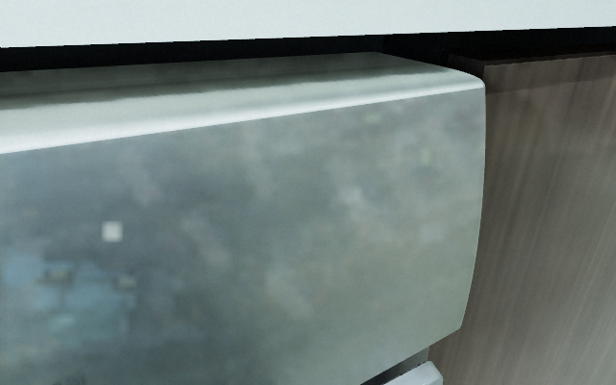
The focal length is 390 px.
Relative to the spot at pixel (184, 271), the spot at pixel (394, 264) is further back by 3.2cm.
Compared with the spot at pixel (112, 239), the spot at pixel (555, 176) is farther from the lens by 11.6cm.
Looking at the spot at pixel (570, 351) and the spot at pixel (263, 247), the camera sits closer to the spot at pixel (263, 247).
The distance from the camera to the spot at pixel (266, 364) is 10.3cm.
